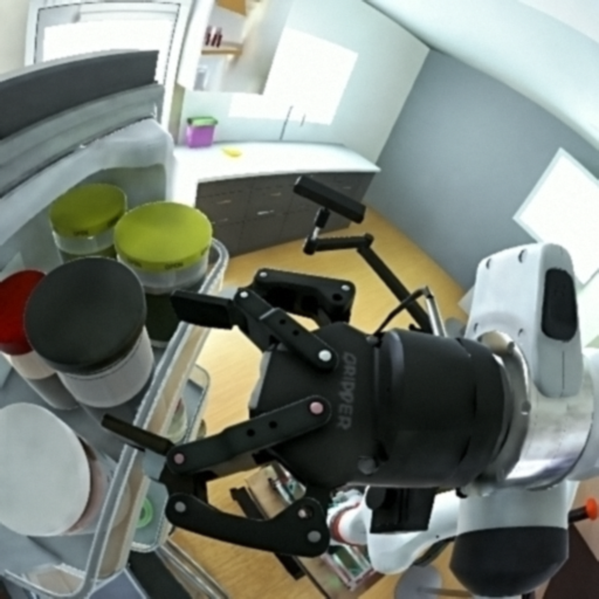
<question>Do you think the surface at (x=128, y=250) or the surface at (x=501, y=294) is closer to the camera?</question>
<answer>Looking at the surface at (x=128, y=250) and the surface at (x=501, y=294), the camera sits closer to the surface at (x=501, y=294).</answer>
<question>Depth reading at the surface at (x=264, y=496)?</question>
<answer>The surface at (x=264, y=496) lies at roughly 83.2 cm from the camera.</answer>
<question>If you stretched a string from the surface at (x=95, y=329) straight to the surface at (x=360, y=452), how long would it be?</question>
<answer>The straight-line distance between the surface at (x=95, y=329) and the surface at (x=360, y=452) is 12.6 cm.</answer>
